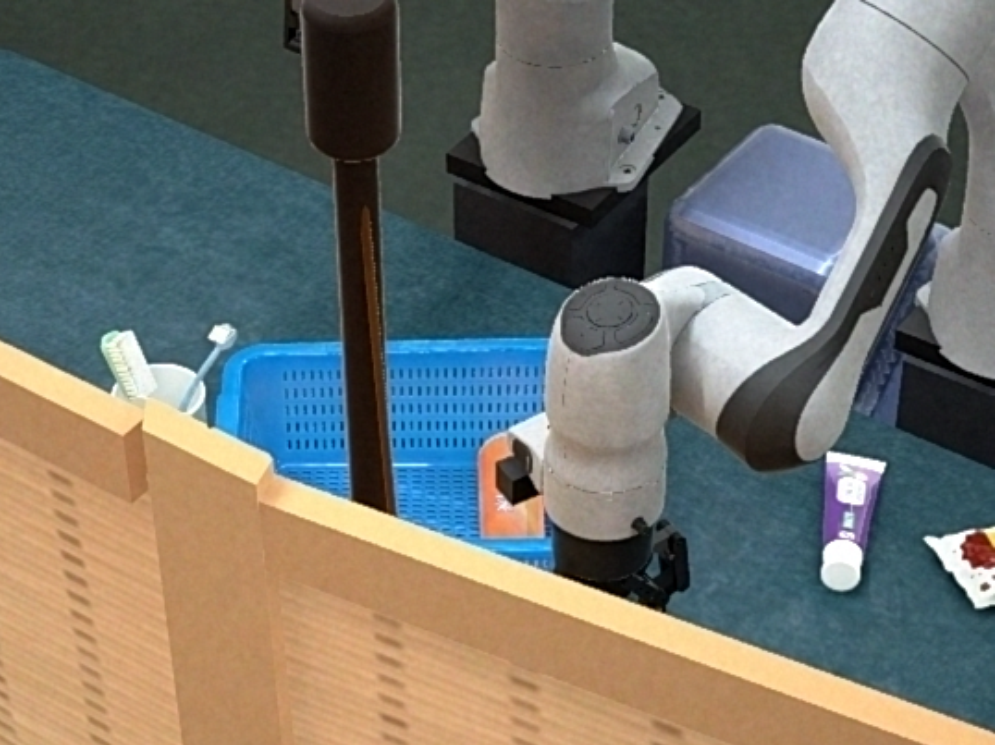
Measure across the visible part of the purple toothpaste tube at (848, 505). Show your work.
Physical span ≈ 4.2 cm
Opposite edges: (824, 500), (872, 511)
Span in the image = √((872 - 824)² + (511 - 500)²) = 49 px
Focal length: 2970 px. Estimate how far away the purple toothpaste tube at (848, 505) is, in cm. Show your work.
Distance from the camera = focal length · physical span / span in the image = 2970 · 4.2 / 49 = 254.6 cm
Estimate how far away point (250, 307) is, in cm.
278.8
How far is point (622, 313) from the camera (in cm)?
203.1
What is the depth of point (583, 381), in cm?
203.1
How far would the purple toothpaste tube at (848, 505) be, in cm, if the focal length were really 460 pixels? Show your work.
Distance from the camera = focal length · physical span / span in the image = 460 · 4.2 / 49 = 39.4 cm
